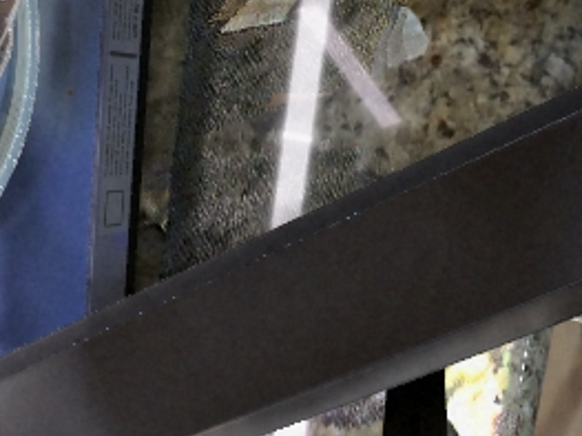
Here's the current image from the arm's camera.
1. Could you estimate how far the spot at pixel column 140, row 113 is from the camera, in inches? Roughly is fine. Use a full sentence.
The camera is separated from the spot at pixel column 140, row 113 by 21 inches.
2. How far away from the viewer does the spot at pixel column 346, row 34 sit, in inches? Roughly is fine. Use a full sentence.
From the lens, the spot at pixel column 346, row 34 is about 19 inches away.
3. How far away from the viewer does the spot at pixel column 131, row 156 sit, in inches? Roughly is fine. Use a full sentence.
From the lens, the spot at pixel column 131, row 156 is about 21 inches away.
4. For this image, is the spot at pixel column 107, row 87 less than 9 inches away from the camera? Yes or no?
No
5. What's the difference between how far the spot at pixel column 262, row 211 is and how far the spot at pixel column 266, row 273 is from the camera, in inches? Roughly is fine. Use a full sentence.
Depth-wise, the spot at pixel column 262, row 211 exceeds the spot at pixel column 266, row 273 by 14 inches.
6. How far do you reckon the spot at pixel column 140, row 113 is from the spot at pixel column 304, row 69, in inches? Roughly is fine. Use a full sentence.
The Euclidean distance from the spot at pixel column 140, row 113 to the spot at pixel column 304, row 69 measures 3 inches.
